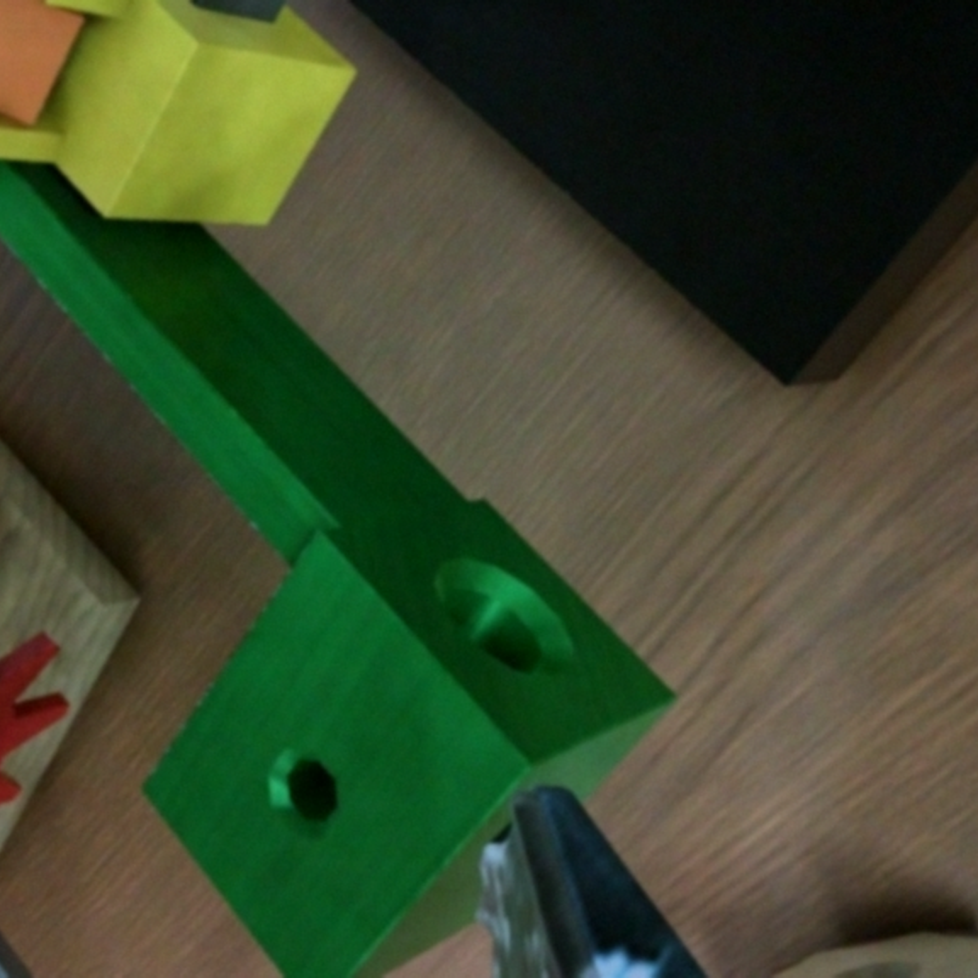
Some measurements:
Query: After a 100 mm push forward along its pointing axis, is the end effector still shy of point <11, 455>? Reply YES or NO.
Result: YES
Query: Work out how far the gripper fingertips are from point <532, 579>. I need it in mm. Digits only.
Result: 65
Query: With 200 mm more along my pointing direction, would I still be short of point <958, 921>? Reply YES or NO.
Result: NO
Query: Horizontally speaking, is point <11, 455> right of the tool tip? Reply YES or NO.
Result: NO
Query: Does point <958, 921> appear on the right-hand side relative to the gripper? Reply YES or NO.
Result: YES
